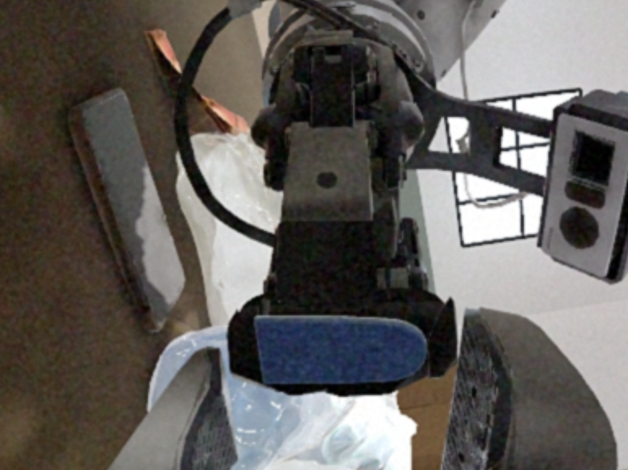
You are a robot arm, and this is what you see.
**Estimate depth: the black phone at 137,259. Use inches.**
Approximately 16.2 in.

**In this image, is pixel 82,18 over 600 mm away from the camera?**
no

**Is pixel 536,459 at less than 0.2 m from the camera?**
yes

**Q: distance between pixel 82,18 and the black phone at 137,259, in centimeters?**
Close to 17.6 cm.

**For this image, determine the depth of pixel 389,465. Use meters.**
It's roughly 0.542 m from the lens.

